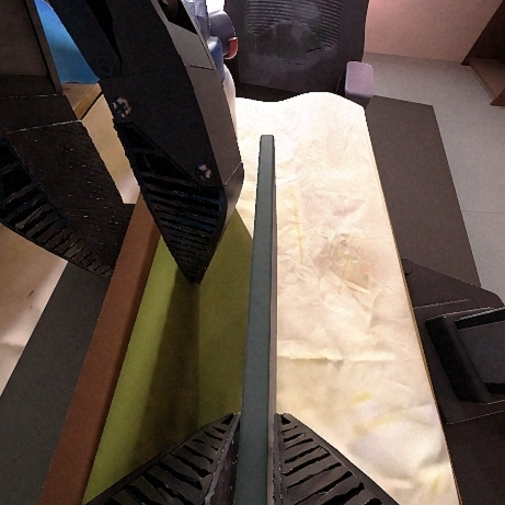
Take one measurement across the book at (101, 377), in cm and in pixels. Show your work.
Physical size: about 1.3 cm
Edges: (81, 371), (117, 383)
Size in the image = sqrt((117 - 81)^2 + (383 - 371)^2) = 38 px
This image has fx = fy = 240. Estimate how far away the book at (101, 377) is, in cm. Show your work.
Depth = focal length * physical size / size in the image = 240 * 1.3 / 38 = 8.2 cm
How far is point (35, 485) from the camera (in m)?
0.114
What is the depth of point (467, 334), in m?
0.531
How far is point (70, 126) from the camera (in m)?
0.084
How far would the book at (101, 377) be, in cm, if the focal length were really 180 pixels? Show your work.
Depth = focal length * physical size / size in the image = 180 * 1.3 / 38 = 6.2 cm
